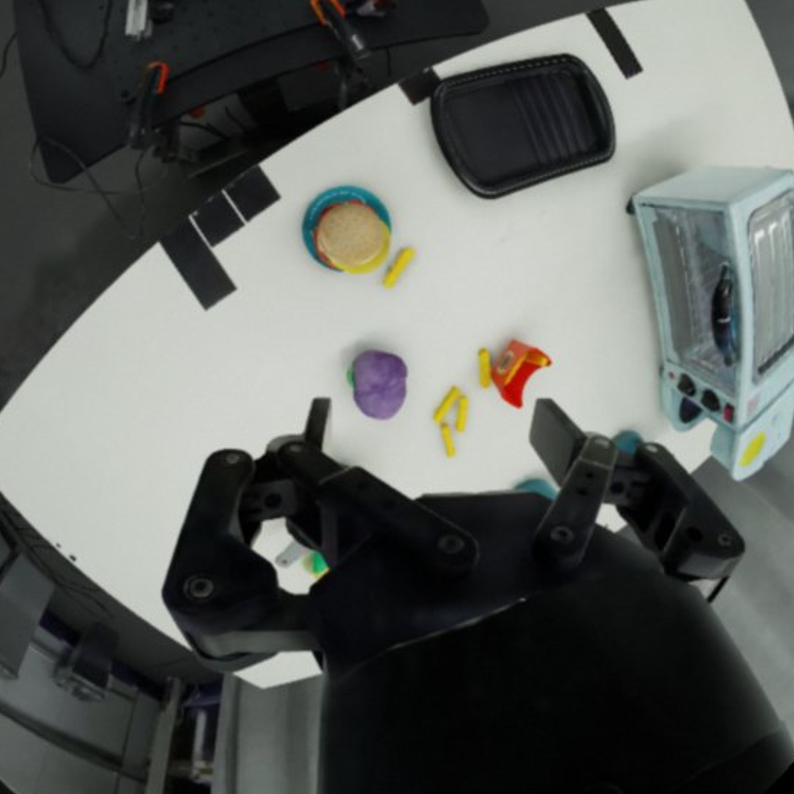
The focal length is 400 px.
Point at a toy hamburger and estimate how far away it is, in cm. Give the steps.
Position in the image: (358, 227)
Edge pixels: (317, 234), (383, 234)
Size in the image = 383 − 317 = 66 px
Actual size ≈ 6.7 cm
Distance from the camera = focal length × actual size ÷ size in the image = 400 × 6.7 ÷ 66 = 40.6 cm
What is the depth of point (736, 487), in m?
0.693
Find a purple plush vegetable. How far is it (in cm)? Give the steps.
Position in the image: (380, 391)
Edge pixels: (376, 349), (376, 418)
Size in the image = 418 − 349 = 69 px
Actual size ≈ 8.0 cm
Distance from the camera = focal length × actual size ÷ size in the image = 400 × 8.0 ÷ 69 = 46.4 cm
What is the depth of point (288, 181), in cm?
41.7
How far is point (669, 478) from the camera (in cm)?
9.4
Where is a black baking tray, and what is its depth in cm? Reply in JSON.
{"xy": [490, 120], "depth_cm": 40.3}
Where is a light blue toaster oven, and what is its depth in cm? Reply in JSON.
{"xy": [702, 326], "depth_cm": 39.6}
